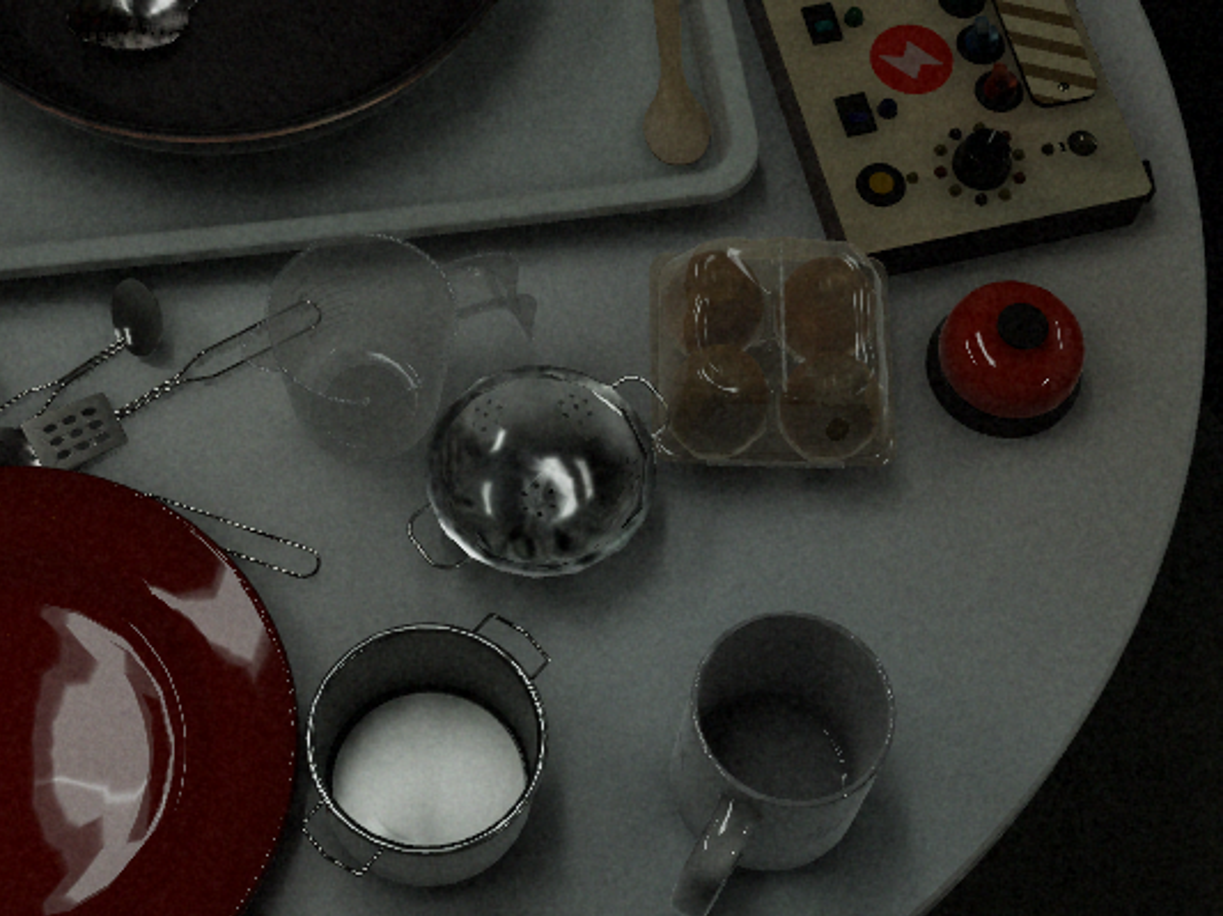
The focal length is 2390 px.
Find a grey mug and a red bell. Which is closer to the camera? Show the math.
Grey mug: at (744, 795), depth ≈ 92.4 cm
Red bell: at (1026, 361), depth ≈ 106.6 cm
Depths: 92.4 < 106.6
Closer to the camera: grey mug
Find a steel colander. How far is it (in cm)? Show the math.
Position in the image: (533, 428)
Edges: (424, 458), (655, 487)
Size in pixels = √((655 - 424)² + (487 - 458)²) = 233 px
Physical size ≈ 10.1 cm
Depth = focal length × physical size / size in pixels = 2390 × 10.1 / 233 = 103.6 cm
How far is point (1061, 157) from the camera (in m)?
1.123
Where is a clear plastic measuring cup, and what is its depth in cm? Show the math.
Position in the image: (370, 311)
Edges: (291, 405), (457, 259)
Size in pixels = √((457 - 291)² + (405 - 259)²) = 221 px
Physical size ≈ 9.6 cm
Depth = focal length × physical size / size in pixels = 2390 × 9.6 / 221 = 103.8 cm
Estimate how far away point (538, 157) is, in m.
1.145
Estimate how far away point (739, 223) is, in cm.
113.8
